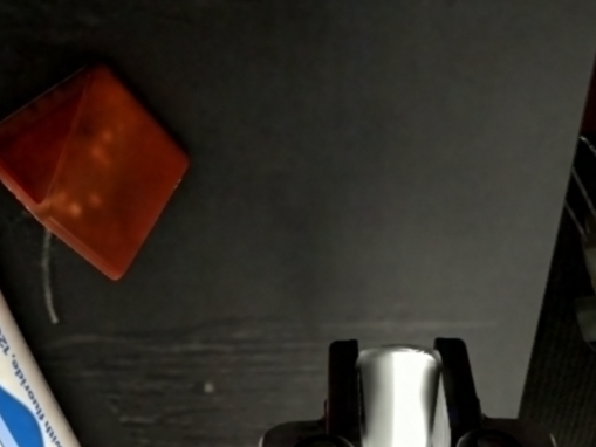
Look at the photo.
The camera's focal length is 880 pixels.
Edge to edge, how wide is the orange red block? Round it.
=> 0.05m
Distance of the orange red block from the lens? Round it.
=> 0.23m
